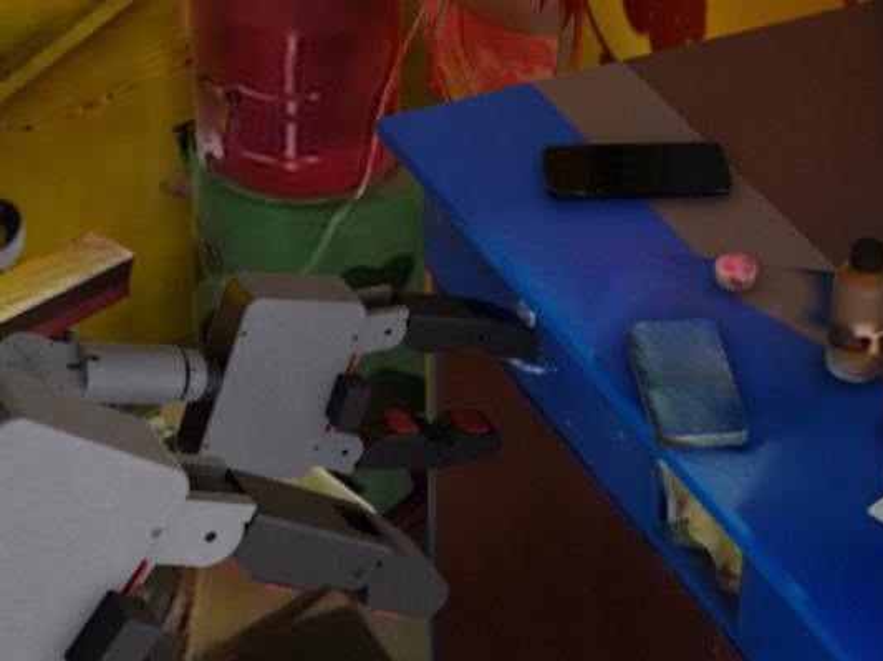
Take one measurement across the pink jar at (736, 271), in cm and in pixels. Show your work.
Real span ~ 3.5 cm
Edge pixels: (715, 271), (757, 271)
Span in pixels = 757 - 715 = 42 px
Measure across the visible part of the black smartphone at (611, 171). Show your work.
Real span ~ 16.7 cm
Edge pixels: (543, 173), (728, 168)
Span in pixels = sqrt((728 - 543)**2 + (173 - 168)**2) = 185 px
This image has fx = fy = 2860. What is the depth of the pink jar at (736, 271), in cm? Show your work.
Depth = focal length * real span / span in pixels = 2860 * 3.5 / 42 = 238.3 cm
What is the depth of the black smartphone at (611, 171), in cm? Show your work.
Depth = focal length * real span / span in pixels = 2860 * 16.7 / 185 = 258.2 cm
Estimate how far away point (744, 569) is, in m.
2.270
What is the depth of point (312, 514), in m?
1.393
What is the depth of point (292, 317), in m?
2.334
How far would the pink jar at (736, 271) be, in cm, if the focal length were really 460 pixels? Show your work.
Depth = focal length * real span / span in pixels = 460 * 3.5 / 42 = 38.3 cm
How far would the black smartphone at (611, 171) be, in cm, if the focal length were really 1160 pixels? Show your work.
Depth = focal length * real span / span in pixels = 1160 * 16.7 / 185 = 104.7 cm
